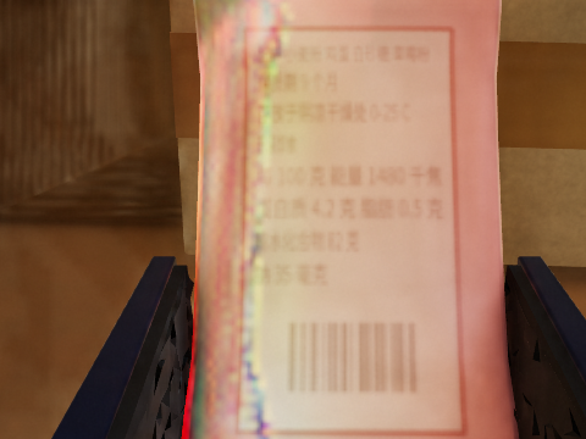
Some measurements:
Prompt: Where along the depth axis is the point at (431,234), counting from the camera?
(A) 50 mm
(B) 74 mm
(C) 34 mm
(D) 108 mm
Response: D

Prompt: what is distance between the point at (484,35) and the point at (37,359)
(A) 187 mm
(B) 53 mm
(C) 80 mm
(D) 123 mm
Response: A

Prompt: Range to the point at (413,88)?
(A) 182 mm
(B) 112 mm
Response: B

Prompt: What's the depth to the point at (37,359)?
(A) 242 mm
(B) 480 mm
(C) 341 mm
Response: A

